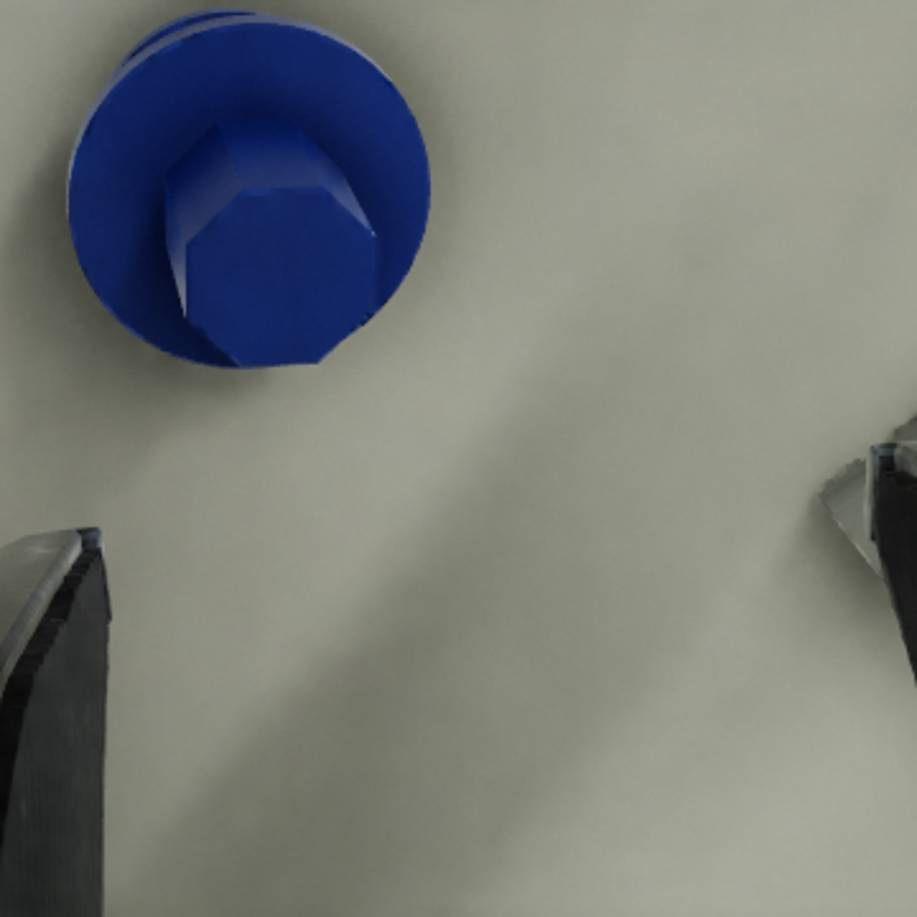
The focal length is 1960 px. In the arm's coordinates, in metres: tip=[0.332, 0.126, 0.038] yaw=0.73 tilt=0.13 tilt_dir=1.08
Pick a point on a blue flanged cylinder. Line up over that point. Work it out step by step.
Blue flanged cylinder: pixel (233, 141)
Going straight down, the gripper lands at: (332, 250)
Error right in the picture: about -0.009 m
Error up in the picture: about 0.016 m
Picture right, in the arm's axes = (cos(yaw), sin(yaw)) = (cos(0.73), sin(0.73)) = (0.745, 0.667)
Picture up, in the arm's axes = (-sin(yaw), cos(yaw)) = (-0.667, 0.745)
Move = error right * picture right + error up * picture up = -0.009 * (0.745, 0.667) + 0.016 * (-0.667, 0.745) = (-0.017, 0.006) m
Target = tip + move = (0.332, 0.126) + (-0.017, 0.006) = (0.315, 0.132) m
Length of the move = sqrt((-0.017)^2 + 0.006^2) = 0.018 m
Lined up before moving (within 0.02 m)? 0.018 < 0.02, so yes
